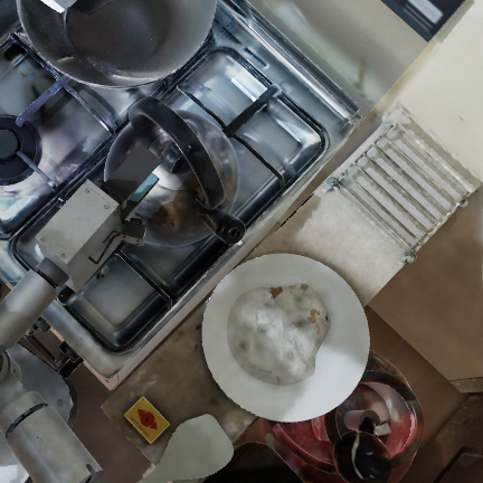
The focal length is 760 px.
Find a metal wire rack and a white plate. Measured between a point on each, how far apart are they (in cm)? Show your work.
Metal wire rack: at (407, 255), depth ≈ 103.7 cm
White plate: at (333, 388), depth ≈ 100.8 cm
Offset in the image plane ≈ 20.6 cm
Depth offset = 103.7 − 100.8 = 2.9 cm
Total distance = √(offset in the image plane² + depth offset²) = √(20.6² + 2.9²) = 20.8 cm
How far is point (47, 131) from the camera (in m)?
1.168
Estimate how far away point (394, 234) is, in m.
1.037
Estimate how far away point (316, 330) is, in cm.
101.9
